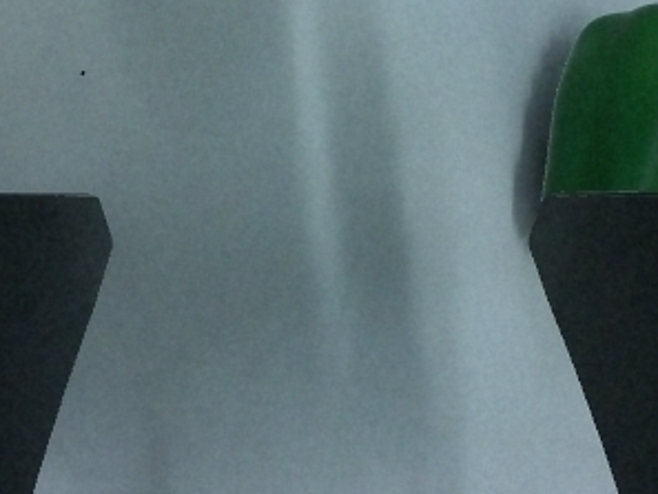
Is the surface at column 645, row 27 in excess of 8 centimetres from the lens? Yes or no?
Yes.
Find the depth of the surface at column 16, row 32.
13.4 centimetres.
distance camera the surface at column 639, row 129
14.7 centimetres.
